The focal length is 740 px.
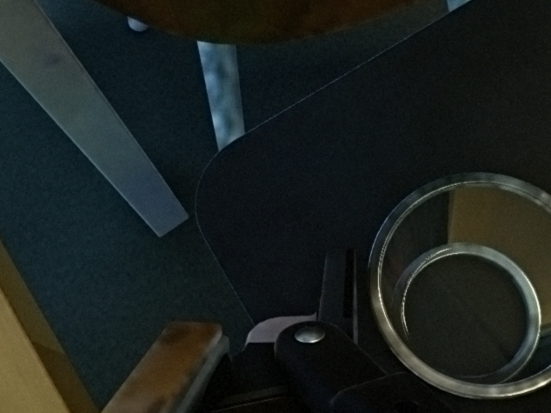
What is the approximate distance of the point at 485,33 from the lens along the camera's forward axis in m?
0.221

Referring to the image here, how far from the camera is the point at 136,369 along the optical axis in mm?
108

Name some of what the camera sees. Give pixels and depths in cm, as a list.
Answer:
- small glass [507,252]: 18.5 cm

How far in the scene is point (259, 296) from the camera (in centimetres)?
20.3

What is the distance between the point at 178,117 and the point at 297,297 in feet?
3.082

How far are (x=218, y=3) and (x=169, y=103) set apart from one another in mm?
586

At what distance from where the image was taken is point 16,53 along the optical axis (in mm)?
616

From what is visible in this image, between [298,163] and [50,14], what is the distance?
3.618 feet

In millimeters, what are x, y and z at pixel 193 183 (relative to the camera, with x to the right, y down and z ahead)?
(-117, -33, 1074)

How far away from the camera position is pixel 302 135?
218 mm

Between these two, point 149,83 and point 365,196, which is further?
point 149,83

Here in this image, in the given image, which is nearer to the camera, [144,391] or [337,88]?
[144,391]

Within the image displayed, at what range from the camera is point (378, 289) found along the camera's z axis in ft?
0.516

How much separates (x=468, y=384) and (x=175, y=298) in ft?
2.923

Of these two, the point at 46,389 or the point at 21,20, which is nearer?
the point at 46,389

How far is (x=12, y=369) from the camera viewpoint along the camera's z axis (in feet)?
0.754

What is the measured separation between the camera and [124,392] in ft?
0.336

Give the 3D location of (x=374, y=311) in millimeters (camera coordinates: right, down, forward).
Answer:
(21, 22, 156)
